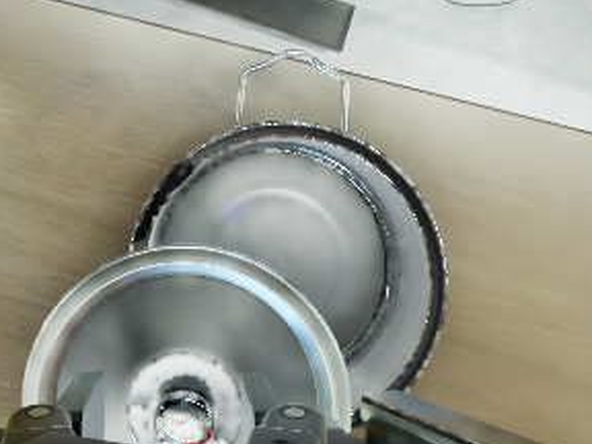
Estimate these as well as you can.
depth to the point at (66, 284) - 21 cm
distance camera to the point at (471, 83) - 96 cm
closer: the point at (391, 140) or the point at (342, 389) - the point at (342, 389)
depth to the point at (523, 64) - 97 cm
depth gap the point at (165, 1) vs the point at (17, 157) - 66 cm
